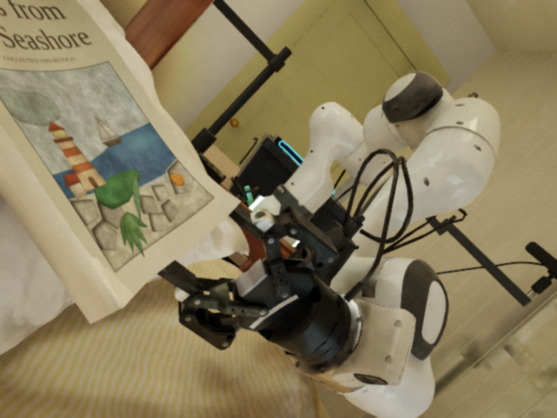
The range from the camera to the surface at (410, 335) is 36 cm.
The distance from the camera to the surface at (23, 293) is 26 cm.
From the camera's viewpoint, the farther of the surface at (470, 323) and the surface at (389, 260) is the surface at (470, 323).
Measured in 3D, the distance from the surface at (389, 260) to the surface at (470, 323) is 145 cm.
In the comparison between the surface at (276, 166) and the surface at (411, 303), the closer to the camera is the surface at (411, 303).
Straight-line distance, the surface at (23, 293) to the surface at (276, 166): 106 cm.
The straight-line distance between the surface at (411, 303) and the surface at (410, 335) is 9 cm.
